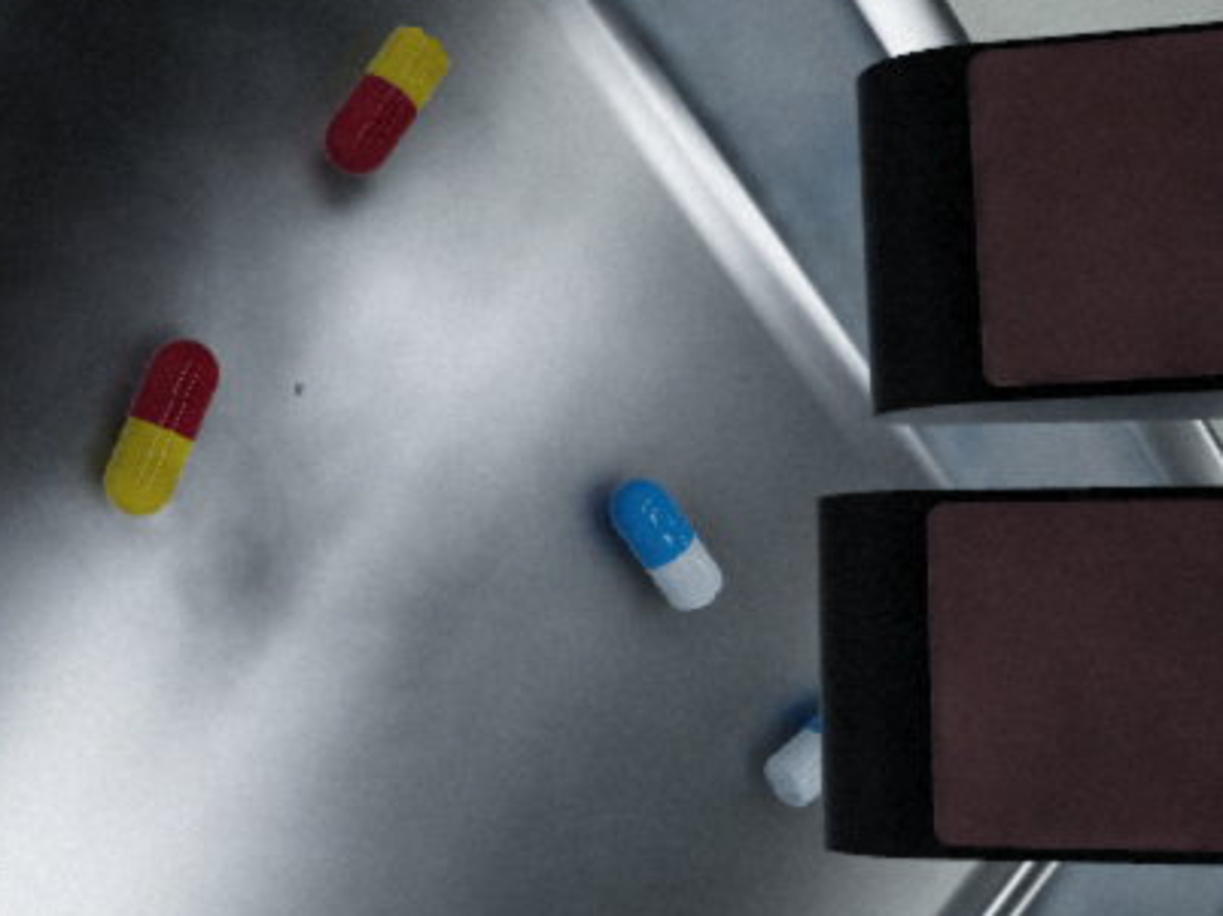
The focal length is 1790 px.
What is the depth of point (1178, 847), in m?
0.119
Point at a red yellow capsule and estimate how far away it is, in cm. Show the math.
Location: (397, 68)
Opposite edges: (337, 169), (430, 36)
Span in the image = √((430 - 337)² + (169 - 36)²) = 162 px
Physical span ≈ 1.8 cm
Distance from the camera = focal length · physical span / span in the image = 1790 · 1.8 / 162 = 19.9 cm
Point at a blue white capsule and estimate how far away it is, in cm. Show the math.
Location: (649, 531)
Opposite edges: (622, 483), (707, 602)
Span in the image = √((707 - 622)² + (602 - 483)²) = 146 px
Physical span ≈ 1.8 cm
Distance from the camera = focal length · physical span / span in the image = 1790 · 1.8 / 146 = 22.1 cm
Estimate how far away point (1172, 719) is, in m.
0.120
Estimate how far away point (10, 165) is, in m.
0.185
